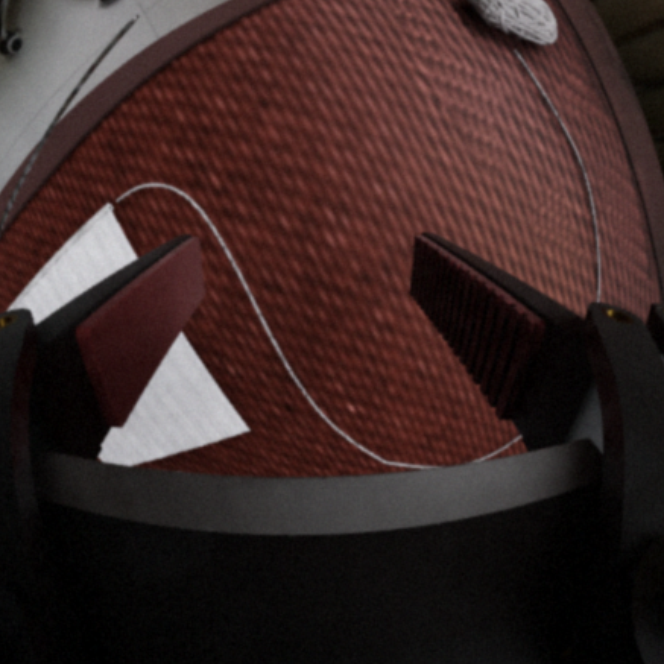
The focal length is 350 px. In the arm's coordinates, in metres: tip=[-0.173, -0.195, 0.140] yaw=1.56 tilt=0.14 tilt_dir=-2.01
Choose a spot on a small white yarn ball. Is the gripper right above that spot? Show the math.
Small white yarn ball: pixel (541, 23)
Going straight down, the gripper lands at: (320, 235)
Offset right in the image ≈ 0.114 m
Offset up in the image ≈ 0.124 m
Image right, in the arm's axes = (cos(yaw), sin(yaw)) = (cos(1.56), sin(1.56)) = (0.011, 1.000)
Image up, in the arm's axes = (-sin(yaw), cos(yaw)) = (-1.000, 0.011)
Move = offset right × image right + offset up × image up = 0.114 × (0.011, 1.000) + 0.124 × (-1.000, 0.011) = (-0.123, 0.115) m
Target = tip + move = (-0.173, -0.195) + (-0.123, 0.115) = (-0.296, -0.080) m
Length of the move = √((-0.123)² + 0.115²) = 0.168 m
Lined up (within 0.02 m)? 0.168 ≥ 0.02, so no
